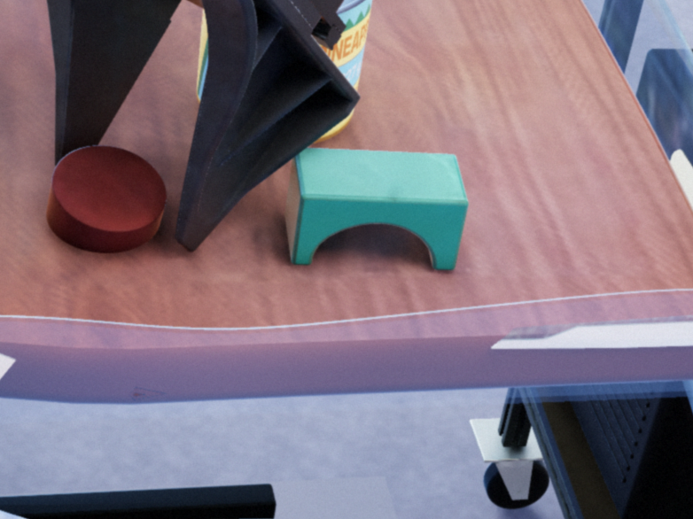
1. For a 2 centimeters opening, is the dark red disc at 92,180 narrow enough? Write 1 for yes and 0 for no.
0
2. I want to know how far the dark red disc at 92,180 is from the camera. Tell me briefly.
About 65.3 centimeters from the camera.
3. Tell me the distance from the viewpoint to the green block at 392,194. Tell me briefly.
Depth: 64.2 centimeters.
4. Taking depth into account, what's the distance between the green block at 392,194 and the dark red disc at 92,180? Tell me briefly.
10.6 centimeters or so.
